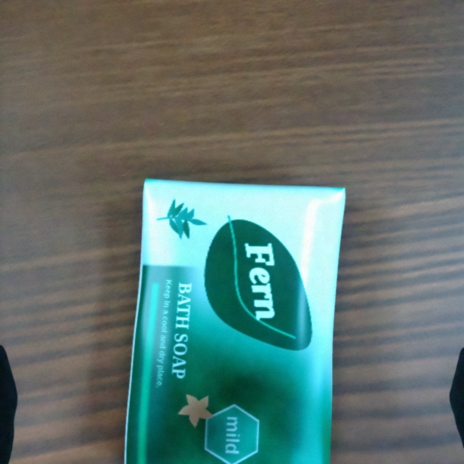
Operator: Check the distance from my fingertips to the point at (190,98). (Unit: metres) Return JSON.
Robot: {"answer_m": 0.104}
Operator: Going by the picture from the wrist, should the gripper shift up or shift down to point at the point at (370,77)? Return JSON.
Robot: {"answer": "up"}
Operator: From the wrist camera, does the point at (349,303) show up left or right of the gripper? Return JSON.
Robot: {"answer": "right"}
Operator: How far away along the pointing direction is the point at (370,77) from the gripper fingertips (metres)? Return JSON.
Robot: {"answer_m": 0.104}
Operator: The point at (370,77) right of the gripper? Return JSON.
Robot: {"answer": true}
